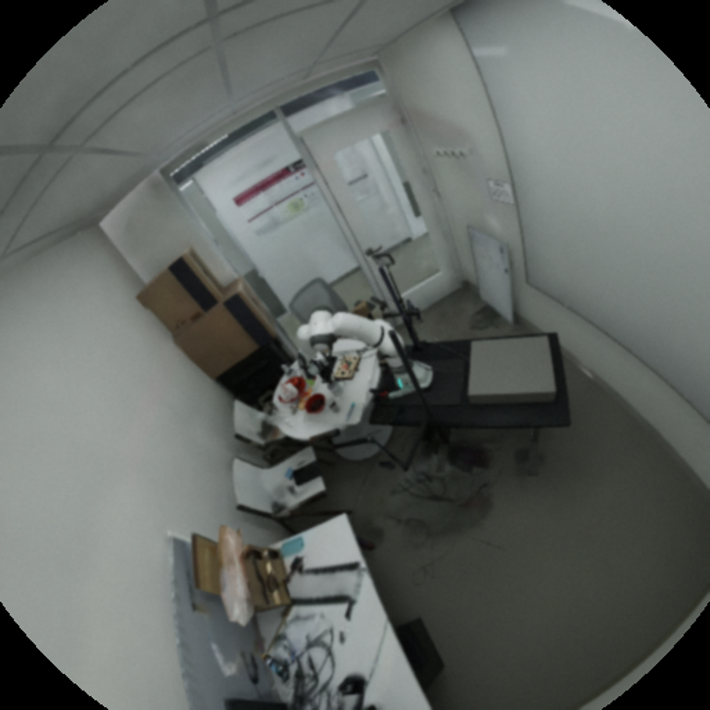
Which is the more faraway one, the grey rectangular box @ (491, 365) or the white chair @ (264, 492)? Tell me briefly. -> The white chair is the farther one.
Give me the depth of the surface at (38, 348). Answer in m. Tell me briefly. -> Somewhere near 0.87 m.
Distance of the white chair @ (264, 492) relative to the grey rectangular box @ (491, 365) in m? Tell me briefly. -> Best guess: 1.80 m.
